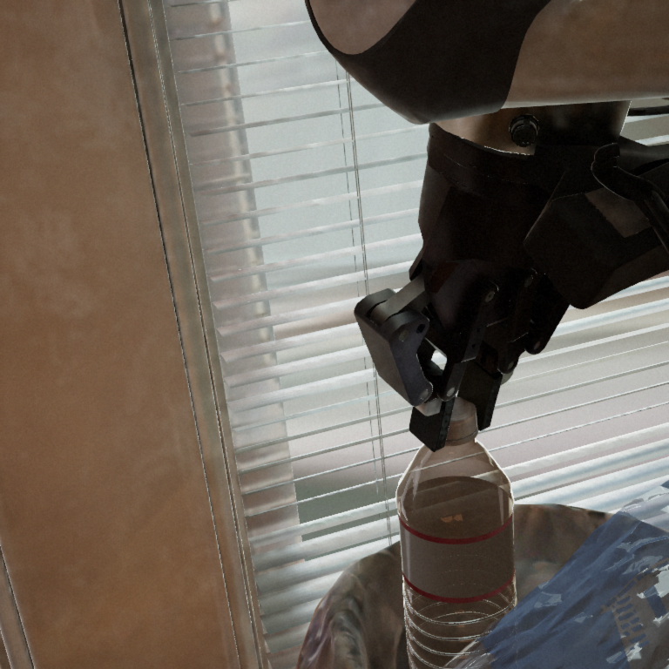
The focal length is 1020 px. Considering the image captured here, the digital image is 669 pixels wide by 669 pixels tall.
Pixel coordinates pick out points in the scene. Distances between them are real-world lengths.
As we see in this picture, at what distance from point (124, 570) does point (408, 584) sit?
23.4 centimetres

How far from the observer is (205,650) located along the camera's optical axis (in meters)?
0.750

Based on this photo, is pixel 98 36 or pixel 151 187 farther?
pixel 151 187

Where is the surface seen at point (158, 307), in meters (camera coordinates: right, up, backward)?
(-0.113, 0.018, -0.655)

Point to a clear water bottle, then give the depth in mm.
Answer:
(452,485), 532 mm

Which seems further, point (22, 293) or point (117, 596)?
point (117, 596)

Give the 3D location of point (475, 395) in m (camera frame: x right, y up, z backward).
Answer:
(0.074, -0.032, -0.539)

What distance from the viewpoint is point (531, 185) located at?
0.415 m

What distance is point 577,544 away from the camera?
25.59 inches

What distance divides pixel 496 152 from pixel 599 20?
0.500ft

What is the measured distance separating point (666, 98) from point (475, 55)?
101 mm

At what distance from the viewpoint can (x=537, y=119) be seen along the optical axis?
0.392 meters

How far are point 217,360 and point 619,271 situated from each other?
407 mm

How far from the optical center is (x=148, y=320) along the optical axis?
656 mm

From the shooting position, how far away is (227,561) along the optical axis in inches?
29.22

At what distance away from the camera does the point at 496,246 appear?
43.5 centimetres

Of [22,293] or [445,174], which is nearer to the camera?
[445,174]

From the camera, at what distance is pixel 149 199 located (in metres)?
0.631
